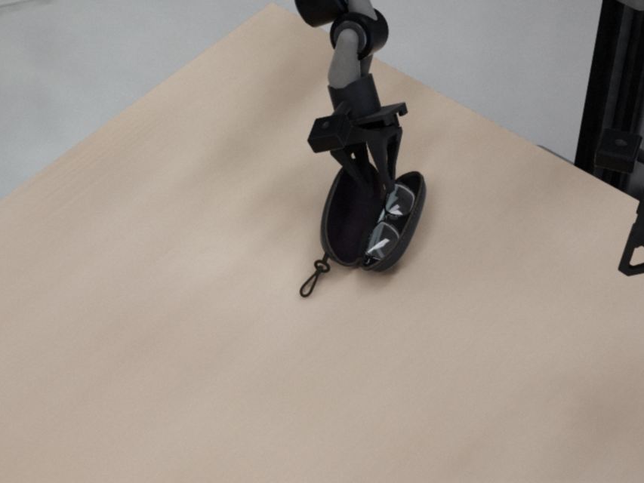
Prompt: the depth at the spot at <273, 468>? Use centimeters. A rough figure will do.
Response: Around 182 centimeters.

Prompt: From the camera, how far is the spot at <90, 458>? Use centimeters. A rough figure will do.
Response: Around 183 centimeters.

Prompt: camera to the spot at <71, 61> distance pls
Use centimeters. A rough figure will do.
Response: Around 341 centimeters.

Prompt: Give the depth of the spot at <158, 127> relative to the camera. Use centimeters. A rough figure will do.
Response: Around 219 centimeters.

Prompt: Estimate the distance from the camera to the spot at <352, 279>. Use centimeters. A rough figure will do.
Response: Around 201 centimeters.

Prompt: I'd like the distance from the camera to the spot at <100, 185>. Use centimeters. A rough figure will do.
Response: Around 212 centimeters.

Prompt: depth of the spot at <155, 22>
Use centimeters. A rough figure will do.
Response: Around 350 centimeters.

